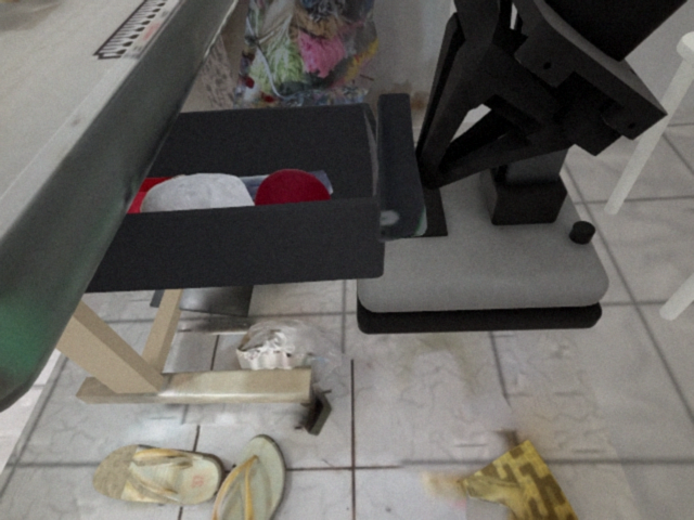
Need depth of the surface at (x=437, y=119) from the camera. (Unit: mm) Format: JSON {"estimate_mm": 196}
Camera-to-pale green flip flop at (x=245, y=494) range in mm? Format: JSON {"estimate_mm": 706}
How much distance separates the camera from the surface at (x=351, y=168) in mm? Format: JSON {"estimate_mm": 293}
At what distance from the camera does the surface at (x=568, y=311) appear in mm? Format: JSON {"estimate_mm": 810}
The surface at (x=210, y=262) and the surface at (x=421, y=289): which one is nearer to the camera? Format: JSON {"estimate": "surface at (x=210, y=262)"}
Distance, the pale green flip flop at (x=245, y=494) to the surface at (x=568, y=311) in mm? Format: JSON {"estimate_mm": 685}
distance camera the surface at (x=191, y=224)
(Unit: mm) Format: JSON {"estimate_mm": 206}
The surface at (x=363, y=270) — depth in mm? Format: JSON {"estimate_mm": 228}
